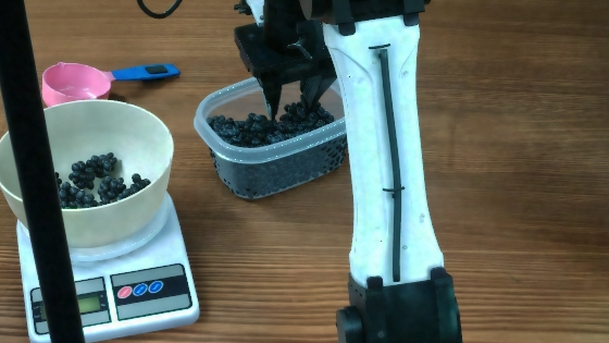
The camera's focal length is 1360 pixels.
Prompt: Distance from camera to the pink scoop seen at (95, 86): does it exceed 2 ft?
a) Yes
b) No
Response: a)

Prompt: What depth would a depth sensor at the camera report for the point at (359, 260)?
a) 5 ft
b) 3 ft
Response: b)

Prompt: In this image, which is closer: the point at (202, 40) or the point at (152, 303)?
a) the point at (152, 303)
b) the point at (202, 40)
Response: a)

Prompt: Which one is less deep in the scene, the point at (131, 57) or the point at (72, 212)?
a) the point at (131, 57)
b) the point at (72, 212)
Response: b)

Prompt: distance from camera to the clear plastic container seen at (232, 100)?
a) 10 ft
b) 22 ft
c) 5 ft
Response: c)

